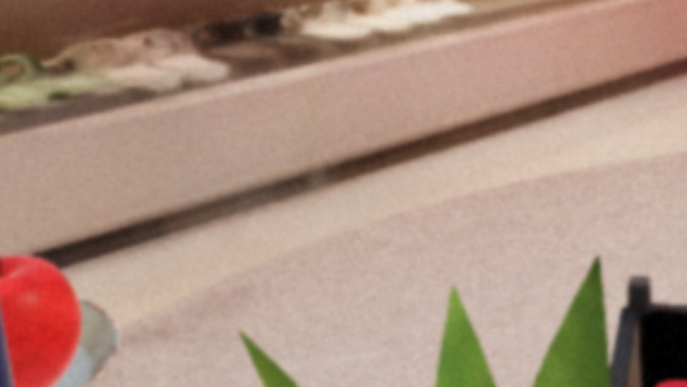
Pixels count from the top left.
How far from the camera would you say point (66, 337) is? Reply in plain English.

In this image, the depth of point (66, 337) is roughly 0.63 m.

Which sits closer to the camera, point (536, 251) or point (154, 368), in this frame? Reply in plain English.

In this photo, of point (536, 251) and point (154, 368), the one closer to the camera is point (154, 368).

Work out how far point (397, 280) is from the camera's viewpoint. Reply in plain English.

The distance from the camera to point (397, 280) is 1.80 m.

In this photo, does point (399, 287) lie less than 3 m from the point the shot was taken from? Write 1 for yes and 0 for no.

1

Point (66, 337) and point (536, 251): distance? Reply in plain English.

Straight-line distance, point (66, 337) to point (536, 251): 1.32 m.

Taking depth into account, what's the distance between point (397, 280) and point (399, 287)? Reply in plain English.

The Euclidean distance from point (397, 280) to point (399, 287) measures 0.03 m.

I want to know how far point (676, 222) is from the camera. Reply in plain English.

Point (676, 222) lies at roughly 1.96 m from the camera.

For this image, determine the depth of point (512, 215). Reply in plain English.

In camera coordinates, point (512, 215) has a depth of 2.04 m.

